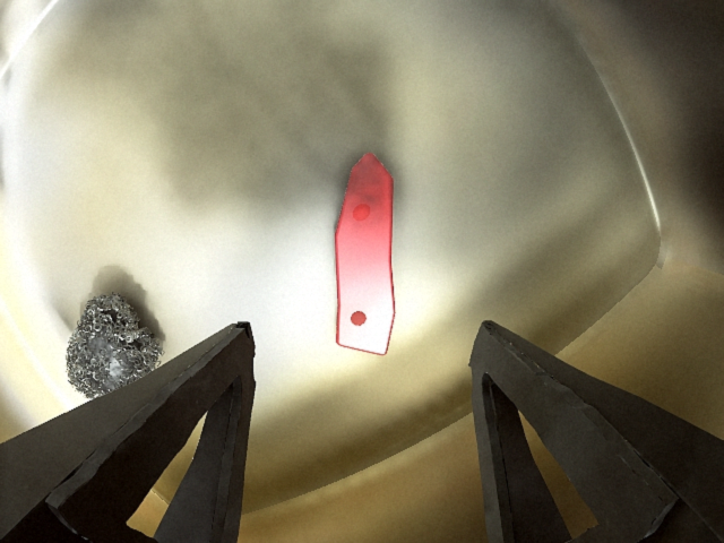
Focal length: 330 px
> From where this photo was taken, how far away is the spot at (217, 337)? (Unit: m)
approximately 0.071 meters
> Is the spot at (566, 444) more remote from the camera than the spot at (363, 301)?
no
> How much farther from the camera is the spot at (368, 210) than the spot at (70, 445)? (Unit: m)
approximately 0.123 meters
